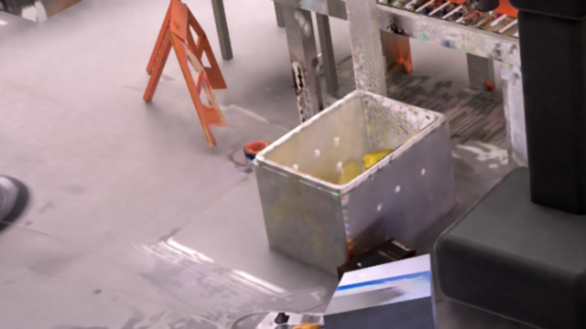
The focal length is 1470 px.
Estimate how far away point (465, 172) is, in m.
4.64
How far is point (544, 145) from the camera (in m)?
3.84
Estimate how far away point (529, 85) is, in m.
3.77
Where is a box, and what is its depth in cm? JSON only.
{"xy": [324, 206], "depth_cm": 412.9}
